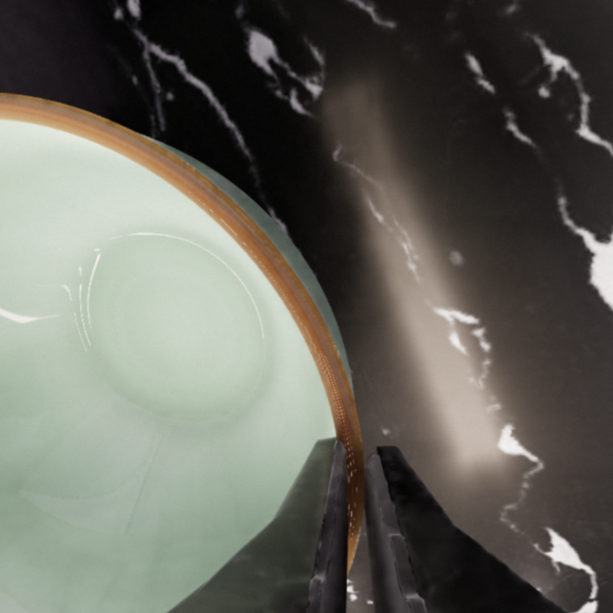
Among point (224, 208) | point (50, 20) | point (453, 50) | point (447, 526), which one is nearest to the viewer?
point (447, 526)

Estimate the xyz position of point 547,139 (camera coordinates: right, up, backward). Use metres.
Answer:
(0.047, 0.032, -0.172)

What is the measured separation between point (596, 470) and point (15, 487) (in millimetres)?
136

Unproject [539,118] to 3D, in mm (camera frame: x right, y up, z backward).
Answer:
(45, 36, -170)

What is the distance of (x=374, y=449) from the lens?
0.222 m

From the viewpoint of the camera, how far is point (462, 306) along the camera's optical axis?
0.639 feet

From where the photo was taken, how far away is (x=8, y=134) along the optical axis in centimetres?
15.6

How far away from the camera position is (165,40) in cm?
19.0

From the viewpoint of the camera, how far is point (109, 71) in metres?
0.198

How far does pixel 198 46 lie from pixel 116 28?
0.75 inches

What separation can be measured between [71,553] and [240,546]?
4.1cm

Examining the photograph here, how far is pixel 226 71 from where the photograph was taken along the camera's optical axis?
0.618ft

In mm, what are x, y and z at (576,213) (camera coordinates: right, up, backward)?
(54, 19, -176)

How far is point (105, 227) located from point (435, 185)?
74 millimetres

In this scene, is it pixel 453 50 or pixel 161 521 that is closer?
pixel 453 50

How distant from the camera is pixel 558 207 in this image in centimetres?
17.7

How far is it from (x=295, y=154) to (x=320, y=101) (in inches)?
0.53

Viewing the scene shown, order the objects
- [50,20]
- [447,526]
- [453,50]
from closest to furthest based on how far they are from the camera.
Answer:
[447,526] < [453,50] < [50,20]

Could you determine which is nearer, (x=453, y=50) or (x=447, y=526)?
(x=447, y=526)

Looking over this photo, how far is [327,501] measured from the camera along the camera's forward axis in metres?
0.113

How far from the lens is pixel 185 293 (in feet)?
0.671

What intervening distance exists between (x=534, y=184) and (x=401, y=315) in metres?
0.043

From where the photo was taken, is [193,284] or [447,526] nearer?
[447,526]
